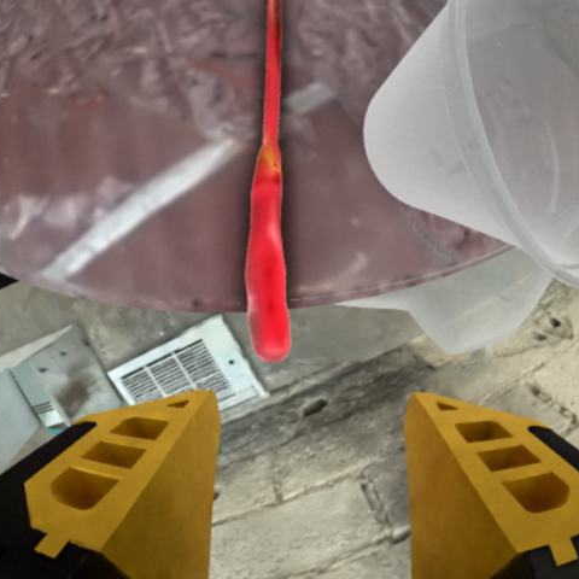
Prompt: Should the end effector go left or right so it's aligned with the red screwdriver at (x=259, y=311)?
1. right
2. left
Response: 2

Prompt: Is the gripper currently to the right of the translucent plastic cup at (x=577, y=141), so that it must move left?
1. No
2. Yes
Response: 1

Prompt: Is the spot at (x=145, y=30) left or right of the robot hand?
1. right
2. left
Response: 2

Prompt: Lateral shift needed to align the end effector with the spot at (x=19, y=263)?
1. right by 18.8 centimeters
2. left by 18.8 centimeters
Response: 2

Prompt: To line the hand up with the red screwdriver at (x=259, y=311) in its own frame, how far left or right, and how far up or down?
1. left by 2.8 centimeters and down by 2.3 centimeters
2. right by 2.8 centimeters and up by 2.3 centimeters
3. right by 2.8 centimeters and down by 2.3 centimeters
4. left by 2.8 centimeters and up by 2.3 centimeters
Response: 1

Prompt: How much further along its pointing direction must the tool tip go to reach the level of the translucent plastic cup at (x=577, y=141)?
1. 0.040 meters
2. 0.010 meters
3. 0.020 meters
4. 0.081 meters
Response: 4

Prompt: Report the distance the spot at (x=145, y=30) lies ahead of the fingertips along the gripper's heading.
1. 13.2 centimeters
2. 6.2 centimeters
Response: 1

